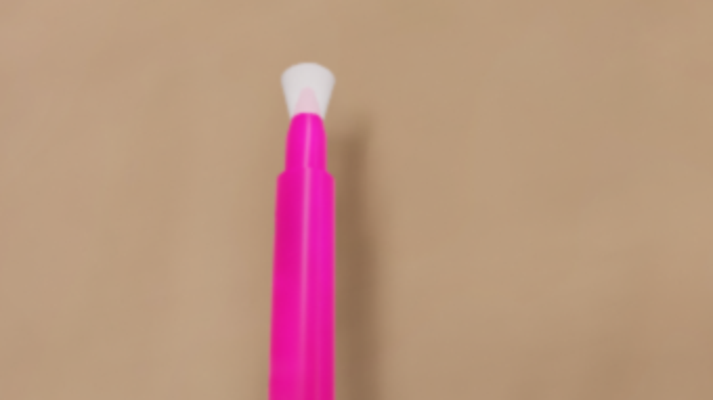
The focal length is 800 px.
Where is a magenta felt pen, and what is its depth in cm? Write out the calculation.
Location: (311, 300)
Opposite edges: (271, 315), (335, 315)
Size in pixels = 335 − 271 = 64 px
Real size ≈ 1.5 cm
Distance from the camera = focal length × real size / size in pixels = 800 × 1.5 / 64 = 18.8 cm
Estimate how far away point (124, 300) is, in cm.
23.3
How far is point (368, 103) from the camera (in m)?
0.270
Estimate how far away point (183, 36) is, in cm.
28.4
